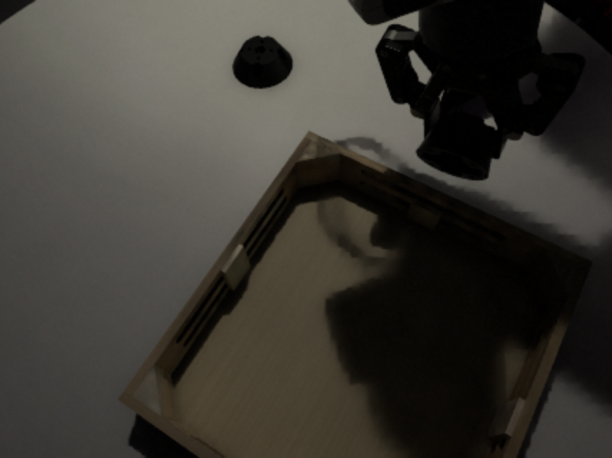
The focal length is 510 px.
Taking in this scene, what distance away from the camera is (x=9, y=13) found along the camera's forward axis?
3.538ft

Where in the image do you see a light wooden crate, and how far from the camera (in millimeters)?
(462, 305), 480 millimeters

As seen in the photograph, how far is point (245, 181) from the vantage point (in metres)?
0.550

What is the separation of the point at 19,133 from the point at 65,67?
0.346ft

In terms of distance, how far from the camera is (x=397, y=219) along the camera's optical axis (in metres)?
0.521

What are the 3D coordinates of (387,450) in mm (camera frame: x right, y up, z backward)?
(68, -184, -428)

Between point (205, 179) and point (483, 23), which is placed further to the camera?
point (205, 179)

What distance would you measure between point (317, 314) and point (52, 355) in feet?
0.826

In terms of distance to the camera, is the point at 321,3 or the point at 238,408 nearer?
the point at 238,408

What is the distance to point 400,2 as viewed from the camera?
0.270 meters

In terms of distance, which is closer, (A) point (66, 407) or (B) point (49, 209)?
(A) point (66, 407)

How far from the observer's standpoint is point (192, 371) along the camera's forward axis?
1.512 feet

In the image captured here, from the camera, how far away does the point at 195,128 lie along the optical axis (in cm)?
58.3

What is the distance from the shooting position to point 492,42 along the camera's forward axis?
1.019 ft

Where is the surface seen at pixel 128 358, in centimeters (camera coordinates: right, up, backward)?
(-16.5, -12.0, -47.0)

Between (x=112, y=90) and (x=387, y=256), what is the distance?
0.385 meters

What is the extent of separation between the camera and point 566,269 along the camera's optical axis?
0.440 meters

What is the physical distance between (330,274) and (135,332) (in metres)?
0.194
